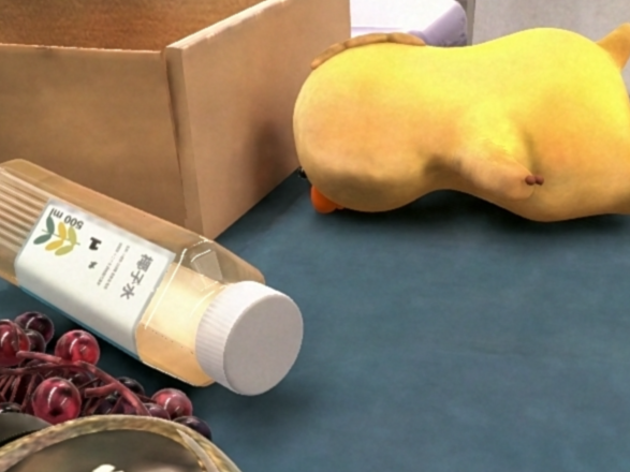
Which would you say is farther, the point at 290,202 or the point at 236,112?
the point at 290,202

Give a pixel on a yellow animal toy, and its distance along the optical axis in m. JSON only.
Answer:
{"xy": [536, 90], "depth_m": 0.485}

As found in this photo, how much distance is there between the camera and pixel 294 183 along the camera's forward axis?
60.6 cm

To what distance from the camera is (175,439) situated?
0.777 ft

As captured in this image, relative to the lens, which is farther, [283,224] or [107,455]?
[283,224]

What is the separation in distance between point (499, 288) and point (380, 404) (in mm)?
116

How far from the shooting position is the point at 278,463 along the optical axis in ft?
1.126

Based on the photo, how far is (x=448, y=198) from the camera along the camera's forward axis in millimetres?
568

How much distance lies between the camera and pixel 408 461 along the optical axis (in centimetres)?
34.0

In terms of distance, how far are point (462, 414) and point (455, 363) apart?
38 millimetres

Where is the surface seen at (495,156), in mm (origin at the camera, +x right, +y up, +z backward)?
(94, 42, -483)

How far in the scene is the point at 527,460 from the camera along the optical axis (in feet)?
1.104

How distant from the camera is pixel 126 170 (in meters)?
0.520

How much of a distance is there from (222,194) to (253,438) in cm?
20.7

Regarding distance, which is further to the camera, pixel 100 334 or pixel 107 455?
pixel 100 334

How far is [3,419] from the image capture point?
260 mm

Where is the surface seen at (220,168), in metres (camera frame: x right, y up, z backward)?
(-0.054, 0.038, -0.529)

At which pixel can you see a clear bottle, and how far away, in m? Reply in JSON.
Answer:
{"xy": [110, 293], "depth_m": 0.377}

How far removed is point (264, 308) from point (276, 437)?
0.052m
